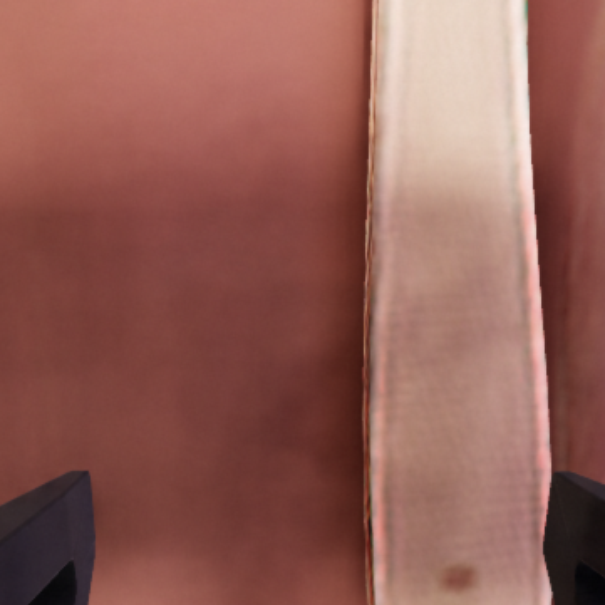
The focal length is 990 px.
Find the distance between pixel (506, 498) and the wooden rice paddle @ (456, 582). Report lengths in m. 0.017m
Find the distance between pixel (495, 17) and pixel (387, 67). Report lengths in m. 0.020m
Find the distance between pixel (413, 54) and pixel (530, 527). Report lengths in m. 0.084m
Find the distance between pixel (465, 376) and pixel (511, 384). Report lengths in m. 0.009m
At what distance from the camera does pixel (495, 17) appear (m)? 0.166m
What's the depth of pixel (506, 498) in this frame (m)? 0.175m
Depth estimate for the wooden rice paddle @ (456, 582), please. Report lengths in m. 0.175m
